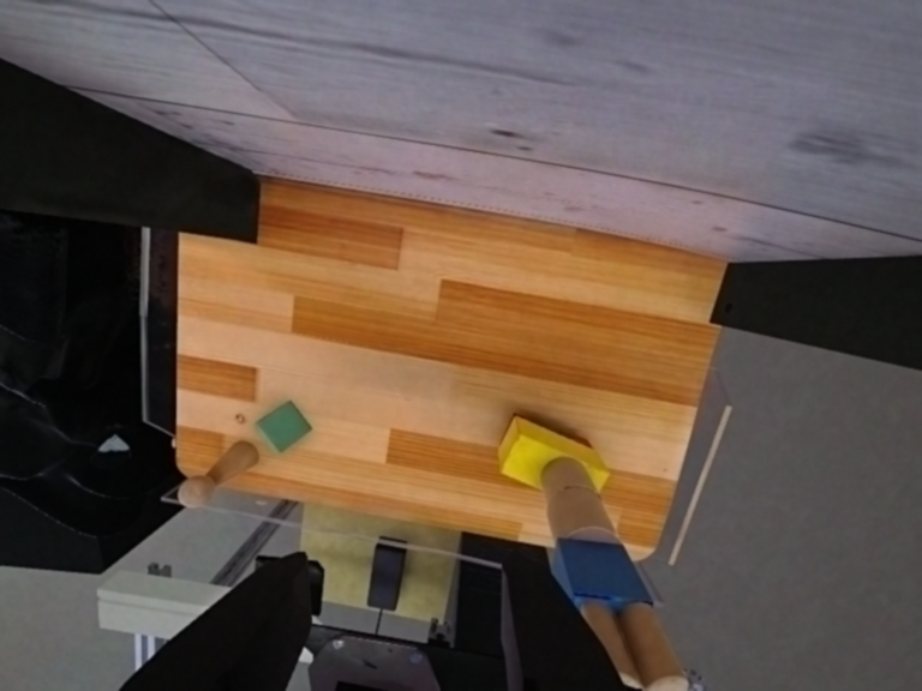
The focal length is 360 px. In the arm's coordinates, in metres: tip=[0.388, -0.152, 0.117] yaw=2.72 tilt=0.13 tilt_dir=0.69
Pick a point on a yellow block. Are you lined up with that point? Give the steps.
Yellow block: pixel (538, 445)
Where the gripper would land: (454, 390)
Offset right in the image ≈ 0.054 m
Offset up in the image ≈ -0.014 m
Image right, in the arm's axes = (cos(yaw), sin(yaw)) = (cos(2.72), sin(2.72)) = (-0.912, 0.409)
Image up, in the arm's axes = (-sin(yaw), cos(yaw)) = (-0.409, -0.912)
Move = offset right × image right + offset up × image up = 0.054 × (-0.912, 0.409) + (-0.014) × (-0.409, -0.912) = (-0.044, 0.035) m
Target = tip + move = (0.388, -0.152) + (-0.044, 0.035) = (0.344, -0.117) m
Distance to move = √((-0.044)² + 0.035²) = 0.056 m
Lined up (within 0.02 m)? 0.056 ≥ 0.02, so no
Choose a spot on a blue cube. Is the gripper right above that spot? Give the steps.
Blue cube: pixel (603, 581)
Where the gripper would land: (454, 390)
Offset right in the image ≈ 0.067 m
Offset up in the image ≈ -0.027 m
Image right, in the arm's axes = (cos(yaw), sin(yaw)) = (cos(2.72), sin(2.72)) = (-0.912, 0.409)
Image up, in the arm's axes = (-sin(yaw), cos(yaw)) = (-0.409, -0.912)
Move = offset right × image right + offset up × image up = 0.067 × (-0.912, 0.409) + (-0.027) × (-0.409, -0.912) = (-0.050, 0.052) m
Target = tip + move = (0.388, -0.152) + (-0.050, 0.052) = (0.338, -0.100) m
Distance to move = √((-0.050)² + 0.052²) = 0.072 m
Lined up (within 0.02 m)? 0.072 ≥ 0.02, so no
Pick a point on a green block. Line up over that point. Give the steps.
Green block: pixel (280, 421)
Where the gripper would land: (454, 390)
Offset right in the image ≈ -0.131 m
Offset up in the image ≈ -0.023 m
Image right, in the arm's axes = (cos(yaw), sin(yaw)) = (cos(2.72), sin(2.72)) = (-0.912, 0.409)
Image up, in the arm's axes = (-sin(yaw), cos(yaw)) = (-0.409, -0.912)
Move = offset right × image right + offset up × image up = -0.131 × (-0.912, 0.409) + (-0.023) × (-0.409, -0.912) = (0.129, -0.033) m
Target = tip + move = (0.388, -0.152) + (0.129, -0.033) = (0.517, -0.185) m
Distance to move = √(0.129² + (-0.033)²) = 0.133 m
Lined up to begin with (within 0.02 m)? 0.133 ≥ 0.02, so no
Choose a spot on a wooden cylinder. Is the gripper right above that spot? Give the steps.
Wooden cylinder: pixel (556, 470)
Where the gripper would land: (454, 390)
Offset right in the image ≈ 0.063 m
Offset up in the image ≈ -0.022 m
Image right, in the arm's axes = (cos(yaw), sin(yaw)) = (cos(2.72), sin(2.72)) = (-0.912, 0.409)
Image up, in the arm's axes = (-sin(yaw), cos(yaw)) = (-0.409, -0.912)
Move = offset right × image right + offset up × image up = 0.063 × (-0.912, 0.409) + (-0.022) × (-0.409, -0.912) = (-0.048, 0.046) m
Target = tip + move = (0.388, -0.152) + (-0.048, 0.046) = (0.340, -0.106) m
Distance to move = √((-0.048)² + 0.046²) = 0.066 m
Lined up (within 0.02 m)? 0.066 ≥ 0.02, so no
